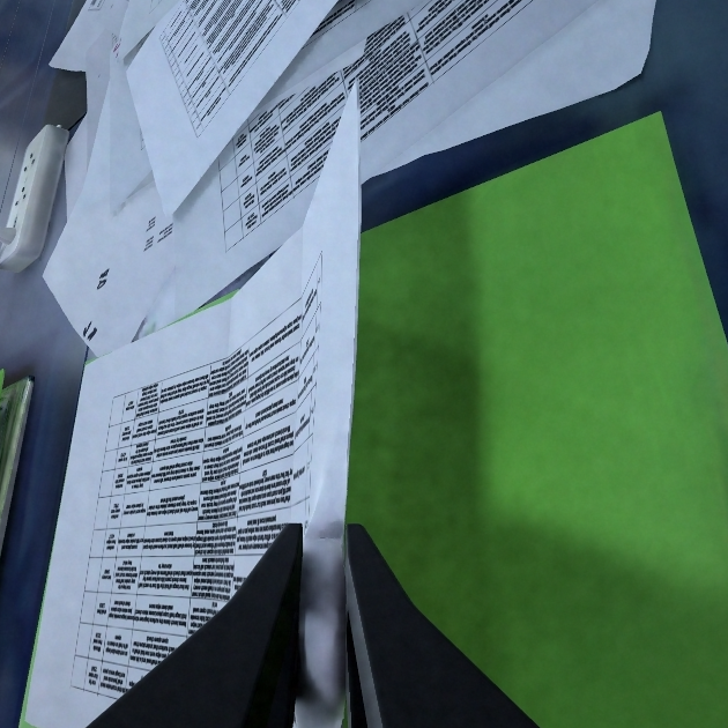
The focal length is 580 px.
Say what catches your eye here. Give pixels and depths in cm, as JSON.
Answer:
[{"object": "white table sheet", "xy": [215, 64], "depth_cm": 37.5}, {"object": "white power strip", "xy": [32, 230], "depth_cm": 52.3}]

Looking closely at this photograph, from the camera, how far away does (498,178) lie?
0.213 meters

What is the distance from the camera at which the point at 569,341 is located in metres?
0.180

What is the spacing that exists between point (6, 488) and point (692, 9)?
48.4cm

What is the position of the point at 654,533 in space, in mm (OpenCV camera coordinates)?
(75, 44, 153)

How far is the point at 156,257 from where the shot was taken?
37.8cm

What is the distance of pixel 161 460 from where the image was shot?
1.004 feet

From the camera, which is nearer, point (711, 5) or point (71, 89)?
point (711, 5)

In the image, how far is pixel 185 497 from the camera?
0.284 m

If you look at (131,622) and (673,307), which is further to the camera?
(131,622)

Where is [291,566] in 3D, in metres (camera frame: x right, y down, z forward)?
(-0.011, 0.031, 0.089)

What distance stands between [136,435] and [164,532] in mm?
67

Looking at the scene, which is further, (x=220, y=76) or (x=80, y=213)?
(x=80, y=213)

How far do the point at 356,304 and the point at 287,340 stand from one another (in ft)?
0.311

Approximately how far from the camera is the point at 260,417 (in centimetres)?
23.8

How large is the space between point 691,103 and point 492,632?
0.170 metres

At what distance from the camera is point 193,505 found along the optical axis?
0.278 metres

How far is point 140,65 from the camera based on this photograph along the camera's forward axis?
1.525 feet
